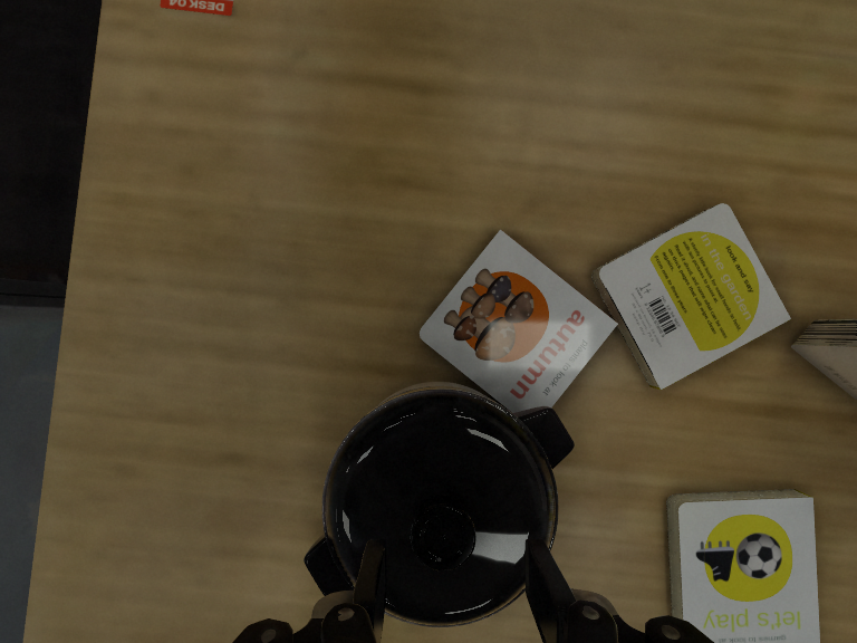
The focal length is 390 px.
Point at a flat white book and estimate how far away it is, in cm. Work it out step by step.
Pixel: (537, 348)
Edge pixels: (458, 282), (575, 376)
Span in pixels = √((575 − 458)² + (376 − 282)²) = 150 px
Physical span ≈ 9.9 cm
Distance = focal length × physical span ÷ span in pixels = 390 × 9.9 ÷ 150 = 25.7 cm
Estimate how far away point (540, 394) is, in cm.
25.5
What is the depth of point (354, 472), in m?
0.20
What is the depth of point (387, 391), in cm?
26.8
